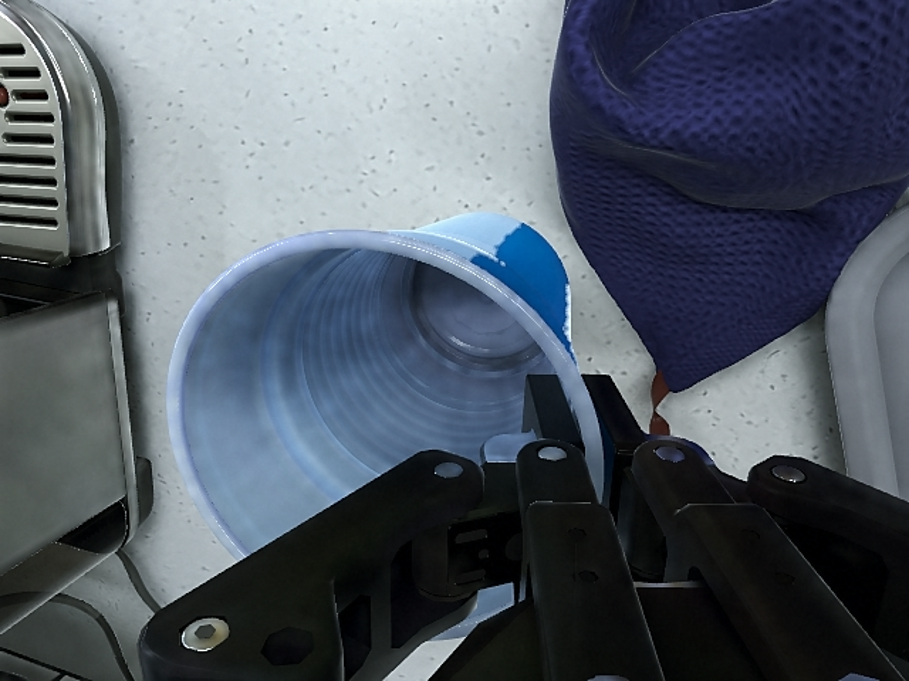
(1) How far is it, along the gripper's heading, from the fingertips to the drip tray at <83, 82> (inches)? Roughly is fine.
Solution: 10 in
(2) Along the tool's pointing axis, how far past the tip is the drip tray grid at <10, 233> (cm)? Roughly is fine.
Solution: 26 cm
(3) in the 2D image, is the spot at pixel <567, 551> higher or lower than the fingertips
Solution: lower
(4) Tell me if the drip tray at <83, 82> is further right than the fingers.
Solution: no
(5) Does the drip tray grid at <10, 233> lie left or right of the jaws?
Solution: left
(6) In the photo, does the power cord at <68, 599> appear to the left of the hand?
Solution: yes
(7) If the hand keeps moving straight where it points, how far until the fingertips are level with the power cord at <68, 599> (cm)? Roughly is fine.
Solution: 24 cm
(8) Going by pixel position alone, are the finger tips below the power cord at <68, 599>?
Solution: no
